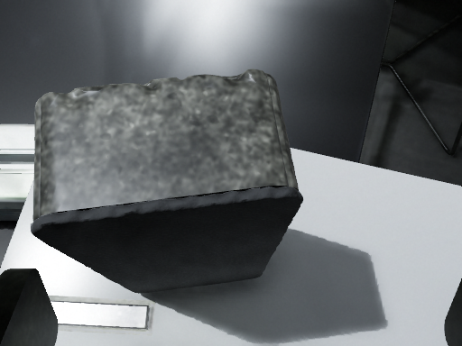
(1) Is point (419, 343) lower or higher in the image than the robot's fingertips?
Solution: lower
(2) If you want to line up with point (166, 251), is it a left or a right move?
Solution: left
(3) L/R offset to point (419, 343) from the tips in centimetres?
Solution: 7.2 right
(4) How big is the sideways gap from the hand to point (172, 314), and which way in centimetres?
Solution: 2.8 left
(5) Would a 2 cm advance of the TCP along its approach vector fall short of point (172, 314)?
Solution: yep
